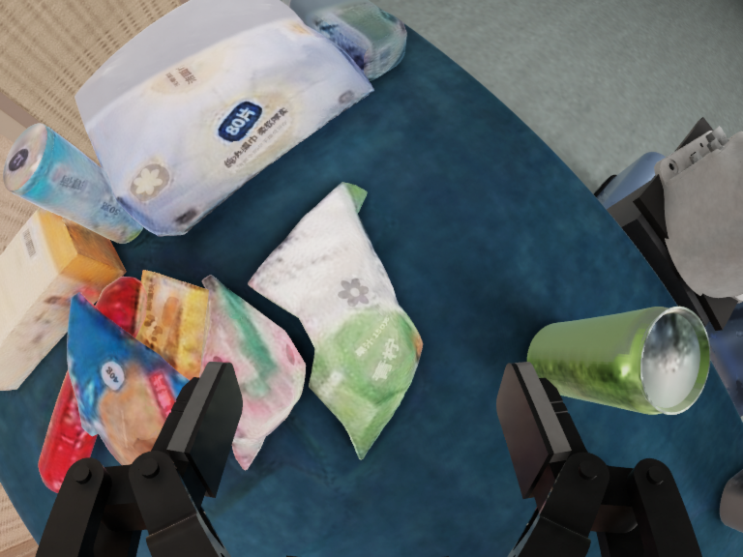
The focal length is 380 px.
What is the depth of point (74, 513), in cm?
5.5
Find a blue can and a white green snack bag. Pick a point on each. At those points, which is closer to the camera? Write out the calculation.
Blue can: at (37, 171), depth ≈ 17.0 cm
White green snack bag: at (352, 294), depth ≈ 24.5 cm
Compare the depths: 17.0 < 24.5
Closer to the camera: blue can
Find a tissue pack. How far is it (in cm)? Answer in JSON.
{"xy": [250, 89], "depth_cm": 24.5}
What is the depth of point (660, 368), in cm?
14.4
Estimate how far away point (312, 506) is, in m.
0.264
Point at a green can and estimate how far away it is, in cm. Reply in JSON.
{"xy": [616, 358], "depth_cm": 15.6}
